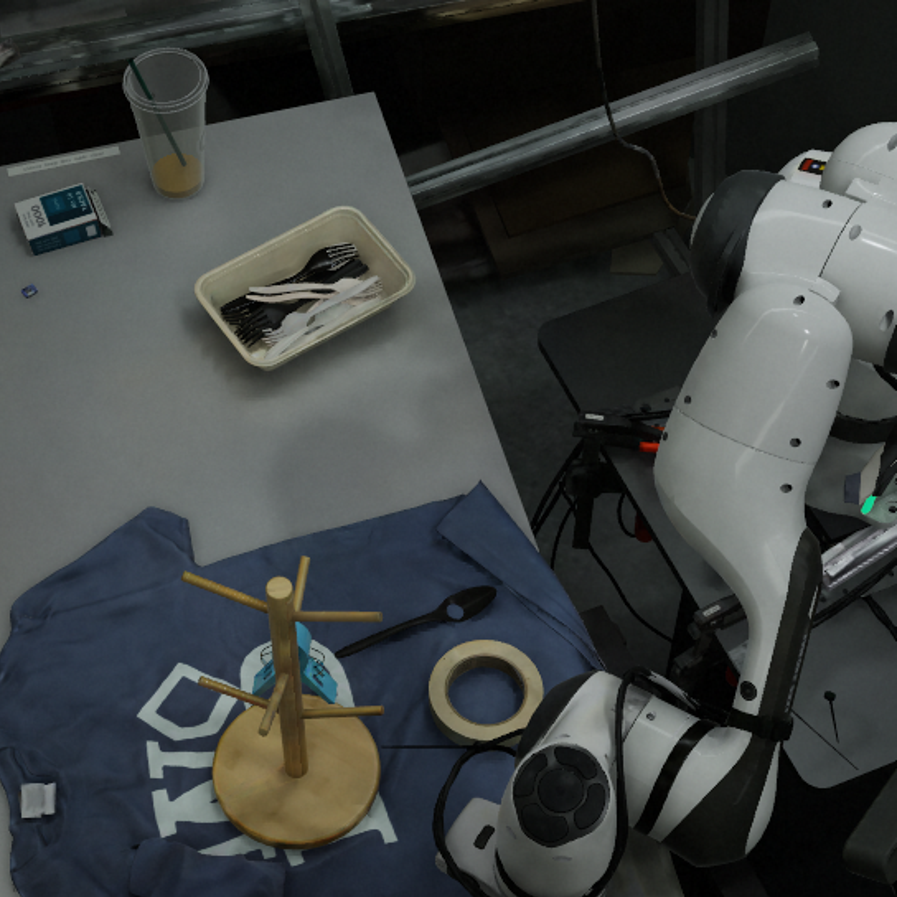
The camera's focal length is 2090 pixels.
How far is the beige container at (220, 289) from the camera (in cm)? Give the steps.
Real size ≈ 21.6 cm
Opposite edges: (222, 330), (388, 242)
Size in the image = √((388 - 222)² + (330 - 242)²) = 188 px
Depth = focal length × real size / size in the image = 2090 × 21.6 / 188 = 240.1 cm
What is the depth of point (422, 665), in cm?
210.3
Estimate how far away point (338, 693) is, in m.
2.086
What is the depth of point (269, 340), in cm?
235.3
